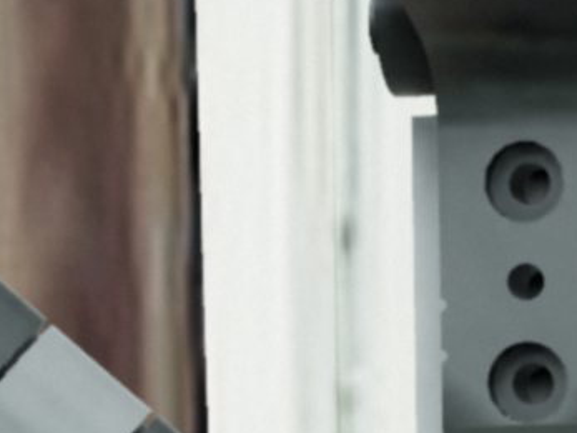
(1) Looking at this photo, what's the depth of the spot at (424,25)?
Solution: 0.363 meters
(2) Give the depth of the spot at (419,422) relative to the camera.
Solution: 0.375 meters
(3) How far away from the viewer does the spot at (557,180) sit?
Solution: 0.368 meters
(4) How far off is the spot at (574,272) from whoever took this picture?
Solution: 0.365 meters
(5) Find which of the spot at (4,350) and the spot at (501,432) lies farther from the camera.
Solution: the spot at (501,432)
